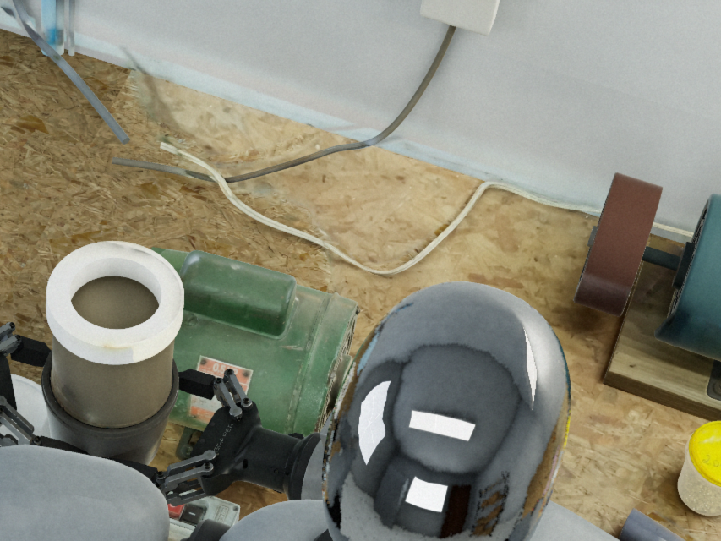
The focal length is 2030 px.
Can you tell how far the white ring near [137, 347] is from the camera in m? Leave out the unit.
1.67
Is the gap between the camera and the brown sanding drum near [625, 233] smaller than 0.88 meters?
nope
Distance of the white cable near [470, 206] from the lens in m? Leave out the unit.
2.28
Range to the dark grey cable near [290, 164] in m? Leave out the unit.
2.27
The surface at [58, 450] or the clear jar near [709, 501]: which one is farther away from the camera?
clear jar near [709, 501]
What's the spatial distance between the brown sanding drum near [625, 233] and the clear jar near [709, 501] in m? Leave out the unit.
0.28
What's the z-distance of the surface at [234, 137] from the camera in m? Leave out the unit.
2.32
